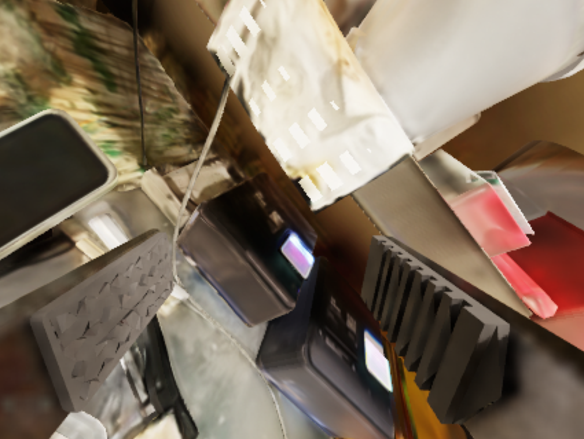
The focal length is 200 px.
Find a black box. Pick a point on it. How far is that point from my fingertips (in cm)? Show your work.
Where the fingertips would meet: pixel (271, 266), depth ≈ 7.1 cm
Black box: pixel (267, 252), depth ≈ 27.3 cm
Forward = object depth - fingertip depth = 27.3 - 7.1 = 20.2 cm
Right of the fingertips ≈ -0.9 cm
Down from the fingertips ≈ 2.5 cm
Total distance = sqrt(forward^2 + right^2 + down^2) = sqrt(20.2^2 + (-0.9)^2 + 2.5^2) = 20.4 cm
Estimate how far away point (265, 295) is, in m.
0.258
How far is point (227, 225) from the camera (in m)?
0.252
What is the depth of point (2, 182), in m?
0.155
